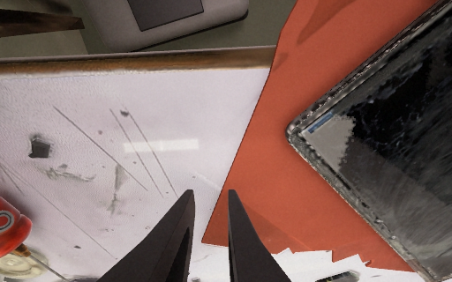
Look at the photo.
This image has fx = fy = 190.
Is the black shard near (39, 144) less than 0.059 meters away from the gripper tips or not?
No
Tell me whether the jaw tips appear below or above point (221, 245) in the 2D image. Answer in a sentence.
In the 2D image, the jaw tips are above point (221, 245).
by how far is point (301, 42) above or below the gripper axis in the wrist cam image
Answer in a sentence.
Seen from the wrist camera, point (301, 42) sits off the gripper axis vertically, at 0.063 meters up.
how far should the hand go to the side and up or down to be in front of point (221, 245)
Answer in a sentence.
Depth aside, aligning with point (221, 245) needs a move of 0.003 meters right and 0.091 meters down.
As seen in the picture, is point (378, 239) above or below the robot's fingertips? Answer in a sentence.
In the picture, point (378, 239) is below the robot's fingertips.
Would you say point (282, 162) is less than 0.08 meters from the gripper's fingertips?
Yes
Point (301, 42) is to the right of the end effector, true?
Yes
